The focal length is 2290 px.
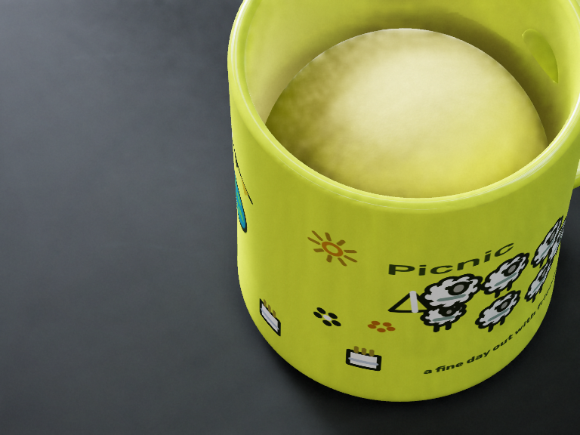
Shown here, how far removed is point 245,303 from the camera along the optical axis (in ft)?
1.988

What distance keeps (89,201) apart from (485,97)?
0.428 ft

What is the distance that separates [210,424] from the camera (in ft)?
1.943

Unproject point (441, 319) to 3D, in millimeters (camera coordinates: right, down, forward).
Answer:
(37, 25, 558)

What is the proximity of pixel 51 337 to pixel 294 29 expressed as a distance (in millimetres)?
106

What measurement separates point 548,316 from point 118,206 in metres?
0.121

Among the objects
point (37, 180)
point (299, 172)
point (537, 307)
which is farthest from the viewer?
point (37, 180)

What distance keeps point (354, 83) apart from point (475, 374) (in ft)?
0.290

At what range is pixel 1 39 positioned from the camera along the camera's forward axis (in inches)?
25.94

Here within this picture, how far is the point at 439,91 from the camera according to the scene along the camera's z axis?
1.796 feet

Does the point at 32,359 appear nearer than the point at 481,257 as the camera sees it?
No

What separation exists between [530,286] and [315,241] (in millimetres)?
64

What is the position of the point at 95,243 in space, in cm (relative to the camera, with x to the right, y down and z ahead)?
(-5.3, 0.7, 62.2)

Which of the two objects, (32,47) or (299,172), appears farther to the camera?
(32,47)

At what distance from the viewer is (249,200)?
55.5 cm

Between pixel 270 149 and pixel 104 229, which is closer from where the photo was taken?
pixel 270 149

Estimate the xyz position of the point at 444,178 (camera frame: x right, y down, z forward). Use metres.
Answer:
(0.036, -0.009, 0.542)

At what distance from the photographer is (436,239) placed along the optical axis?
52.5 cm

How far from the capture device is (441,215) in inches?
20.32

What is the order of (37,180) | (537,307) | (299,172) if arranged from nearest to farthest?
(299,172) < (537,307) < (37,180)

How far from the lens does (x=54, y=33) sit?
66.0 cm

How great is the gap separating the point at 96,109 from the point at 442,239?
15.4 centimetres

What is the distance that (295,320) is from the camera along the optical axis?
1.893 feet
